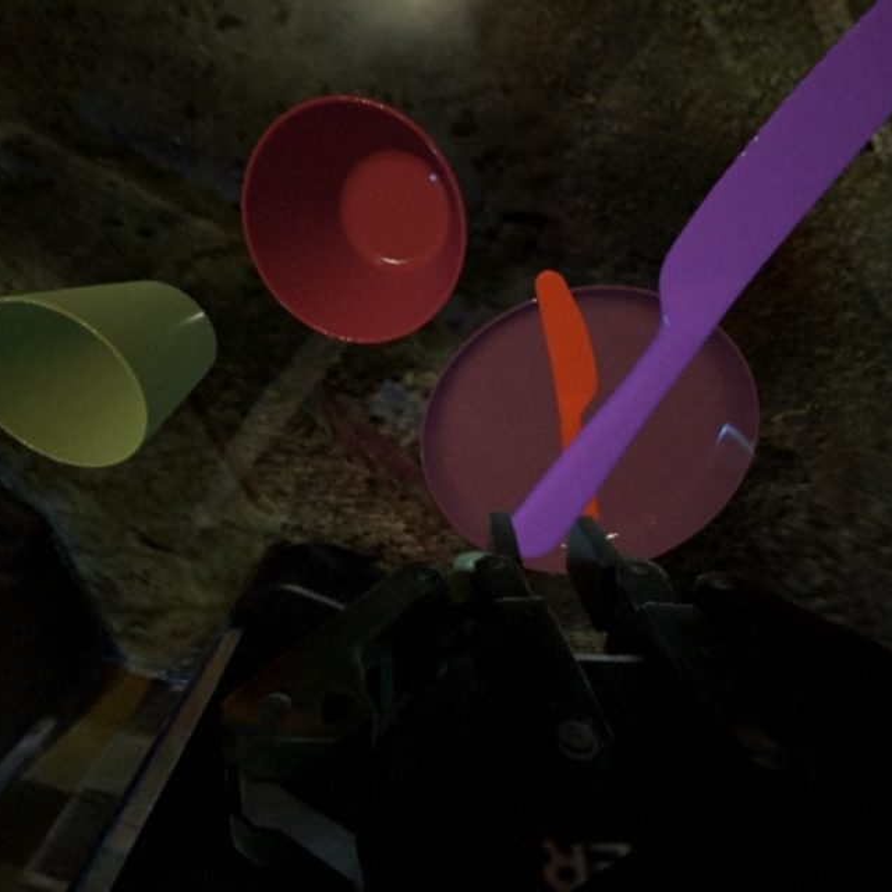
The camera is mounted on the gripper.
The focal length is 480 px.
* **the pinkish-red cup seen at column 356, row 194 aperture needed:** 3.0 inches
